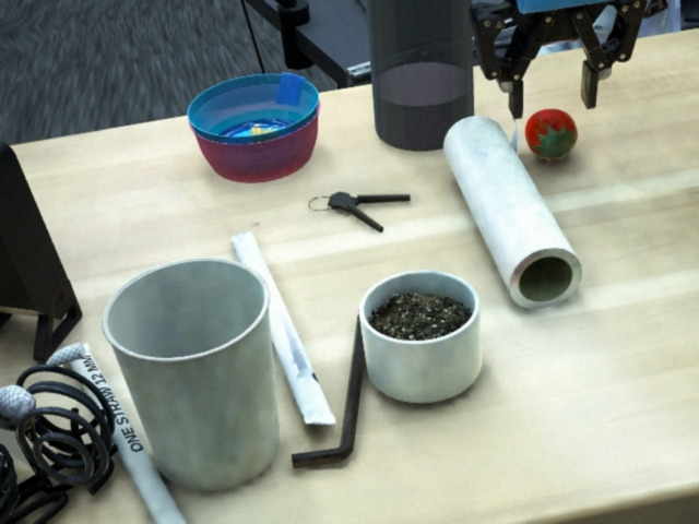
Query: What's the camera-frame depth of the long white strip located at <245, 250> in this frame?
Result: 908 millimeters
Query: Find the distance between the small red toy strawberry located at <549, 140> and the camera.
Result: 972 millimeters
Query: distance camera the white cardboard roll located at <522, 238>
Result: 816 millimeters
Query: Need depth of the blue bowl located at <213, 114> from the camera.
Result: 1065 millimeters
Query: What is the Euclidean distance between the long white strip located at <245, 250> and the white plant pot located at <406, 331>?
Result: 199 millimeters
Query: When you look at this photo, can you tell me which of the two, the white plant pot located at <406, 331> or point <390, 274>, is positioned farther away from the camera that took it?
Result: Point <390, 274>
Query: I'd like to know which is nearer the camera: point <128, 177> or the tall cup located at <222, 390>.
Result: The tall cup located at <222, 390>
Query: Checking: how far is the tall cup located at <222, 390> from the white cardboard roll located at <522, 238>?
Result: 266 millimeters
